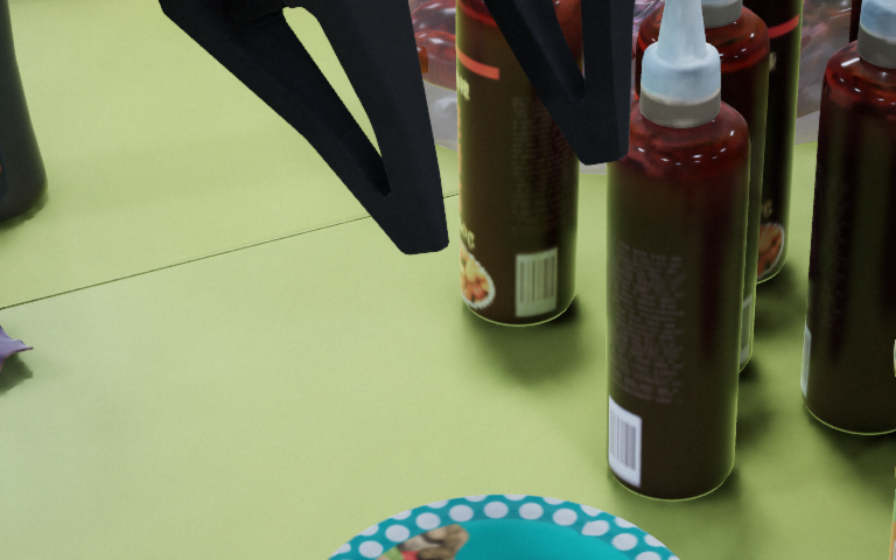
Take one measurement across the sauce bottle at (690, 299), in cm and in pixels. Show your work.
Actual size ≈ 5.0 cm
Edges: (605, 299), (743, 300)
Size in the image = √((743 - 605)² + (300 - 299)²) = 138 px
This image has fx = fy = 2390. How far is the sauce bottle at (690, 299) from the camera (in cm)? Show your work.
Depth = focal length × actual size / size in the image = 2390 × 5.0 / 138 = 86.6 cm
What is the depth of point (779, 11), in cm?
95.1
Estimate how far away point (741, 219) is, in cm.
84.4
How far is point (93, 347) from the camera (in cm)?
99.8
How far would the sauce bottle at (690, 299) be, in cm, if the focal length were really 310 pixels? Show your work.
Depth = focal length × actual size / size in the image = 310 × 5.0 / 138 = 11.2 cm
